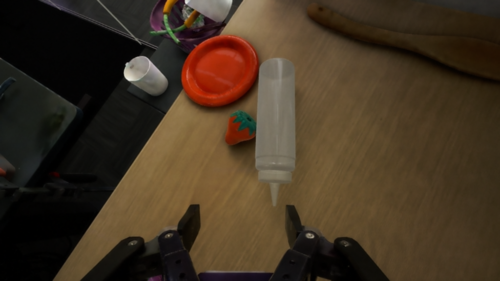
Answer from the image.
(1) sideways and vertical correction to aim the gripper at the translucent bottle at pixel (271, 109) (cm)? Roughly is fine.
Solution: right by 3 cm; up by 8 cm
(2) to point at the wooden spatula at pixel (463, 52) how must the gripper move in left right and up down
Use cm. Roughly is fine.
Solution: right by 28 cm; up by 15 cm
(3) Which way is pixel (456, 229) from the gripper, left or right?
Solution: right
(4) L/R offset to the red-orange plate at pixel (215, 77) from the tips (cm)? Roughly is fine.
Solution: left by 5 cm
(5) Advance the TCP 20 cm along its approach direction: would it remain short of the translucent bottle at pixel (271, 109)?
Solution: no
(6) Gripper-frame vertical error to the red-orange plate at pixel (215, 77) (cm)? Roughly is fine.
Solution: up by 13 cm
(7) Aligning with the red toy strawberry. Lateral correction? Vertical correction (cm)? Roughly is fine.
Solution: left by 1 cm; up by 5 cm
